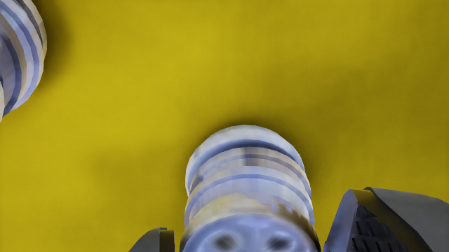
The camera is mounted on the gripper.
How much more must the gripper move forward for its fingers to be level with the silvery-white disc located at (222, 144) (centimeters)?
About 1.4 cm
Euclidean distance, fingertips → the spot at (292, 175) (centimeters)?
About 1.5 cm
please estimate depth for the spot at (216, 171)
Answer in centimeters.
About 9.3 cm
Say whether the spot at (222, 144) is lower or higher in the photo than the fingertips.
Higher
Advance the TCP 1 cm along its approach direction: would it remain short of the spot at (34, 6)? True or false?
True
